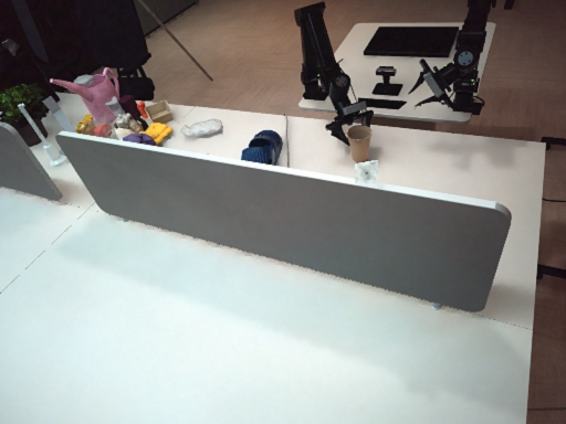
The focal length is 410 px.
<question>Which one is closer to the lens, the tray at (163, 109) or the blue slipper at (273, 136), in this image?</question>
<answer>The blue slipper.</answer>
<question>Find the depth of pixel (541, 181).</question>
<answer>Around 119 centimeters.</answer>
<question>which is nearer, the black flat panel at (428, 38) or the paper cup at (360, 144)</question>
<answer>The paper cup.</answer>
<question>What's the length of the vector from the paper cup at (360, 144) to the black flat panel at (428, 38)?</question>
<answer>Around 91 centimeters.</answer>
